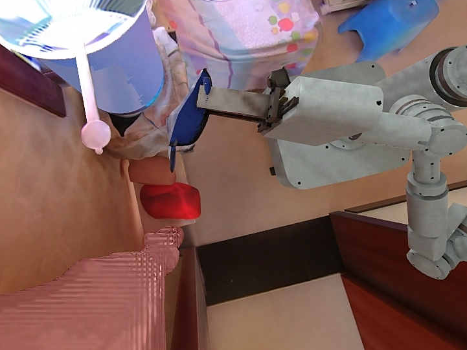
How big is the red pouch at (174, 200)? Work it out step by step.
True span ~ 21.6 cm
Endpoints: (140, 200), (200, 200)
Span in pixels = 200 - 140 = 60 px
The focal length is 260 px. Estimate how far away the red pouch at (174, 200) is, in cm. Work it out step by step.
Distance = focal length * true span / span in pixels = 260 * 21.6 / 60 = 93.6 cm
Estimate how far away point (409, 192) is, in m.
0.436
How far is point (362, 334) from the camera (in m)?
1.318
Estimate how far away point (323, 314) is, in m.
1.371
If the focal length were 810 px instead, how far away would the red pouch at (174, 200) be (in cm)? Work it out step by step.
Distance = focal length * true span / span in pixels = 810 * 21.6 / 60 = 291.6 cm
